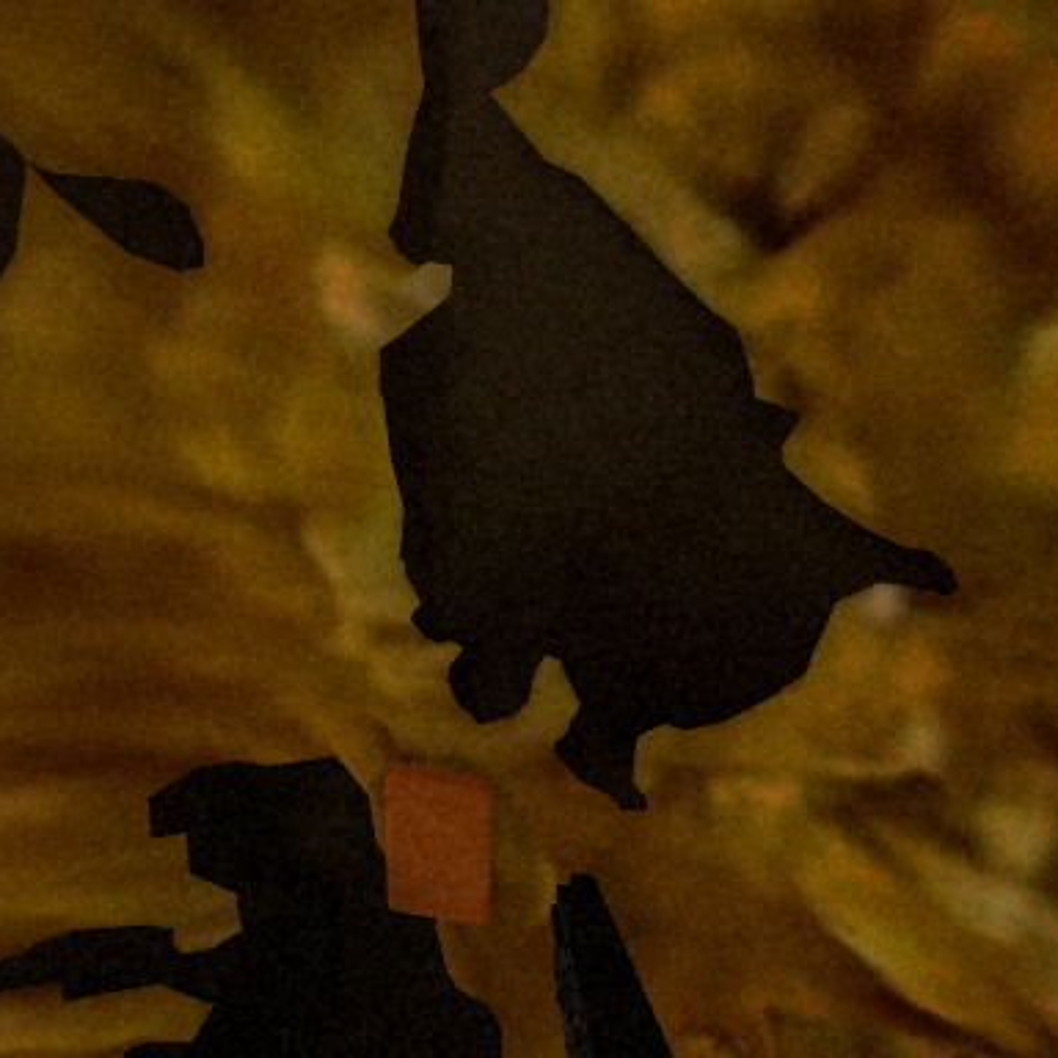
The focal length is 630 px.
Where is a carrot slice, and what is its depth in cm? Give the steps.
Position in the image: (420, 816)
Opposite edges: (386, 843), (490, 843)
Size in the image = 490 - 386 = 104 px
Physical size: about 1.9 cm
Distance from the camera = focal length * physical size / size in the image = 630 * 1.9 / 104 = 11.5 cm
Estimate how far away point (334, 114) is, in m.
0.08
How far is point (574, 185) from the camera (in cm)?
9.3
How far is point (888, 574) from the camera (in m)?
0.11
